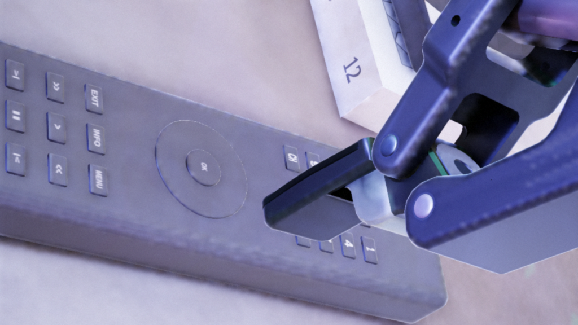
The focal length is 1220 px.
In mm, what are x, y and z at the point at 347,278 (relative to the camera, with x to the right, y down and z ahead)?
(18, 35, 370)

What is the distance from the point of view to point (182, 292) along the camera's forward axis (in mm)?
350

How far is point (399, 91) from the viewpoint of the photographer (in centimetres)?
43.0

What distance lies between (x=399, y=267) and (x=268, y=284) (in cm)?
4.7

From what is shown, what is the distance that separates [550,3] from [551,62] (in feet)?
0.095

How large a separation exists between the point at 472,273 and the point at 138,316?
0.156 m

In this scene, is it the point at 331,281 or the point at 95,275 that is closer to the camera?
the point at 95,275

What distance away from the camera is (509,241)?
24.0 centimetres

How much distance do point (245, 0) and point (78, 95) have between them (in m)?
0.115

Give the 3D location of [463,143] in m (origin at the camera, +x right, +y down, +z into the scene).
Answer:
(0.039, -0.004, 0.273)

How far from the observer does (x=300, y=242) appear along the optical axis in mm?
362

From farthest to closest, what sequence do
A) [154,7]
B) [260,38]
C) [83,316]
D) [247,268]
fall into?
[260,38] > [154,7] > [247,268] > [83,316]

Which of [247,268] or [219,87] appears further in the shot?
[219,87]

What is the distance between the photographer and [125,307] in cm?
33.5

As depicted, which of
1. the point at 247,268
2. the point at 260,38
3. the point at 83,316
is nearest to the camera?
the point at 83,316

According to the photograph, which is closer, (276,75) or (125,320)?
(125,320)

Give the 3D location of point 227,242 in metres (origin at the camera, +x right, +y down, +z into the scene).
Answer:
(-0.017, 0.023, 0.344)

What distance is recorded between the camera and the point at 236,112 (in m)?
0.401

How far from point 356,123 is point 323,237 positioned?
0.150 meters

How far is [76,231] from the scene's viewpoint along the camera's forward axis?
32.1 centimetres

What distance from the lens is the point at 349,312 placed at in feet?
1.281

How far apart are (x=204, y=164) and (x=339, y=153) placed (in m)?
0.087

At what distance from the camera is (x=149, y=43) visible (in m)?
0.391
